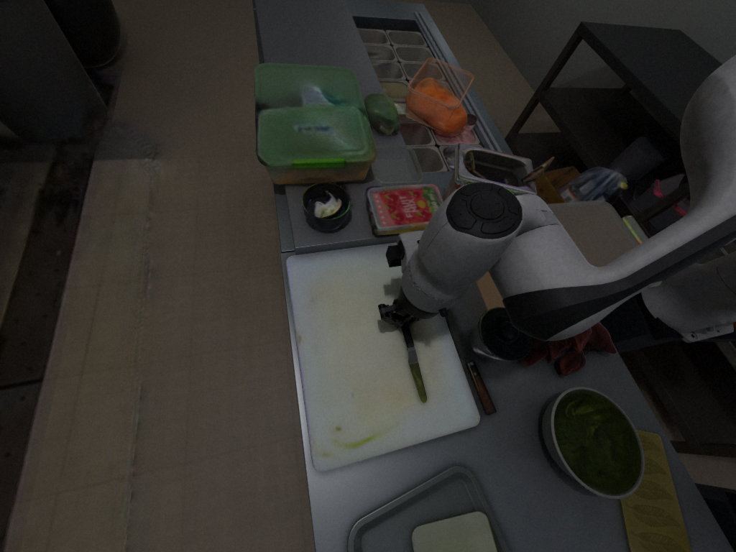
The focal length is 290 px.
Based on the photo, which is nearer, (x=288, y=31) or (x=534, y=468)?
(x=534, y=468)

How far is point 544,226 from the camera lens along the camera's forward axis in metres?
0.318

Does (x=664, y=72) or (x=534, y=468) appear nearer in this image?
(x=534, y=468)

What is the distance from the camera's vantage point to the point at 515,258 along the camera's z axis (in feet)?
1.052

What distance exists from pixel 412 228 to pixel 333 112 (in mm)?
347

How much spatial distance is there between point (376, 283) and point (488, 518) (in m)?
0.444

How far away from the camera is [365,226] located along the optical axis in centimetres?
65.3

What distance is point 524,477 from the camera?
1.670 ft

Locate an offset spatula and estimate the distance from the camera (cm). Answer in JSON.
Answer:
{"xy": [412, 364], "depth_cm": 55.2}

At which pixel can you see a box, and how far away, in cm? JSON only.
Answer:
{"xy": [298, 143], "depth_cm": 63.0}

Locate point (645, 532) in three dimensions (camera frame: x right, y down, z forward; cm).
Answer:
(47.6, 44.1, 49.5)

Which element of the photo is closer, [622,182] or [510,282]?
[510,282]

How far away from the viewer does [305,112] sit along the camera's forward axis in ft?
2.225

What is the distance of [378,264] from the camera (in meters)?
0.643

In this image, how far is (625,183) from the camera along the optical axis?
4.311 ft

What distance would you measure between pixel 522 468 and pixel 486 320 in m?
0.266

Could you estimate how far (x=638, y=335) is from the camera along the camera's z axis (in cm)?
70.6

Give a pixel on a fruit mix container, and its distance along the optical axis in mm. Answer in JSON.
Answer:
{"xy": [406, 211], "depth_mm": 633}

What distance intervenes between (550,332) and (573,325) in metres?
0.022

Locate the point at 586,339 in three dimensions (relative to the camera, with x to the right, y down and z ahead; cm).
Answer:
(45.2, 13.1, 59.6)
